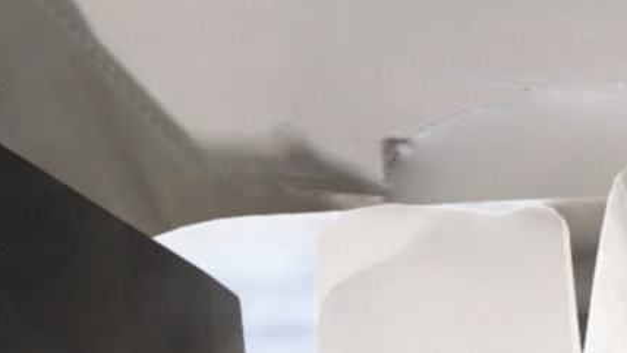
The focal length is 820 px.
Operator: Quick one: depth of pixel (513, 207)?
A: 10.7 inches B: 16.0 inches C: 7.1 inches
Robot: C
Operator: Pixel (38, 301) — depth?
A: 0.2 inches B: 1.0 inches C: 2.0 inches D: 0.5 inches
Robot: C
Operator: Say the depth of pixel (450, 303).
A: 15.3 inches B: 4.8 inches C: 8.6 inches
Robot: B
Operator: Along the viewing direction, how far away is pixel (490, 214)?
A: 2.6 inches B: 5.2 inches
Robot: B
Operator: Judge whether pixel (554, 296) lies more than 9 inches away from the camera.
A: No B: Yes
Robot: A
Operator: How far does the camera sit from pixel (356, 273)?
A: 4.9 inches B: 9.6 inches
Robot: A
